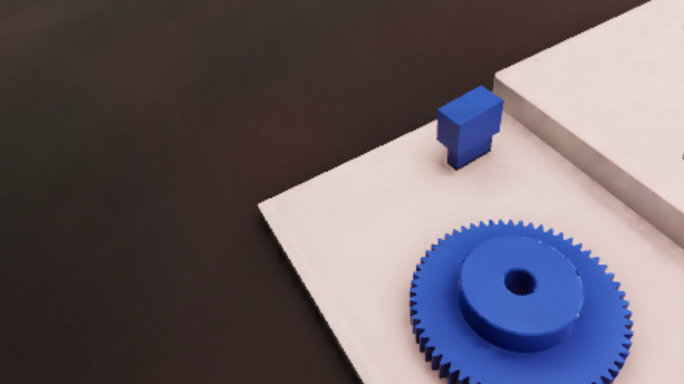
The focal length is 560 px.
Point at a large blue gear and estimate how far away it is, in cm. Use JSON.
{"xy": [550, 308], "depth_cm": 15.4}
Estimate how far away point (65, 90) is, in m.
0.322
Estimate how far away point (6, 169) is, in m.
0.282
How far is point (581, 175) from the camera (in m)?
0.209
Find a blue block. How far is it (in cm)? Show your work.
Pixel: (469, 126)
Endpoints: (441, 143), (502, 109)
Apparent size = √((502 − 441)² + (143 − 109)²) = 70 px
Physical size ≈ 2.5 cm
Depth = focal length × physical size ÷ apparent size = 560 × 2.5 ÷ 70 = 20.0 cm
